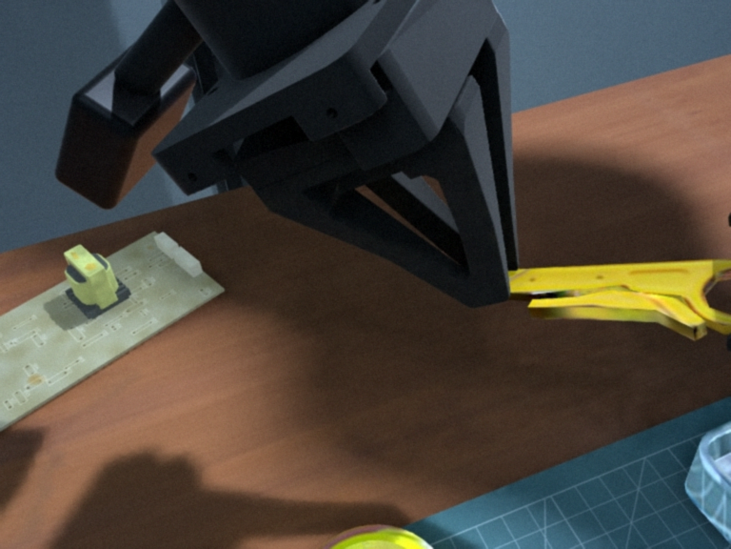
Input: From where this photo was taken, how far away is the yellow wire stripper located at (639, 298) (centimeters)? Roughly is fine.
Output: 21 cm or so.
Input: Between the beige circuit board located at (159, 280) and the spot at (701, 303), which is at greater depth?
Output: The beige circuit board located at (159, 280), it's more distant.
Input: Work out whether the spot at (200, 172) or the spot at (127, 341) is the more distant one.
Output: The spot at (127, 341).
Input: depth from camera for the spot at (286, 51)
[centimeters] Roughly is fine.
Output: Depth: 18 cm.
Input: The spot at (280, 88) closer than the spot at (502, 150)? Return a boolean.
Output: true
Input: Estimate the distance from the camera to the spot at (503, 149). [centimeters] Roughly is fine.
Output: About 21 cm.
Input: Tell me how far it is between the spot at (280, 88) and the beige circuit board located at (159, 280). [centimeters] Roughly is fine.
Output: Around 24 cm, point to point.
